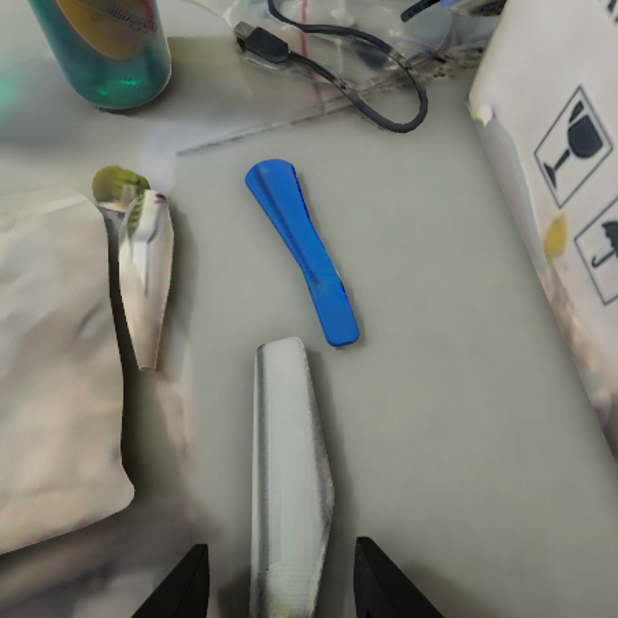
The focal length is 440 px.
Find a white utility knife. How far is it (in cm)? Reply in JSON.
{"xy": [280, 611], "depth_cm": 10.3}
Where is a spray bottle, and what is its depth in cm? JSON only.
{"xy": [119, 17], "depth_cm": 13.7}
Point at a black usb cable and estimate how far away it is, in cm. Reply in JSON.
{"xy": [255, 41], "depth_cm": 17.1}
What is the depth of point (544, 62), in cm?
12.5
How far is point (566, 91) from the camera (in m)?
0.118
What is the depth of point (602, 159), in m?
0.110
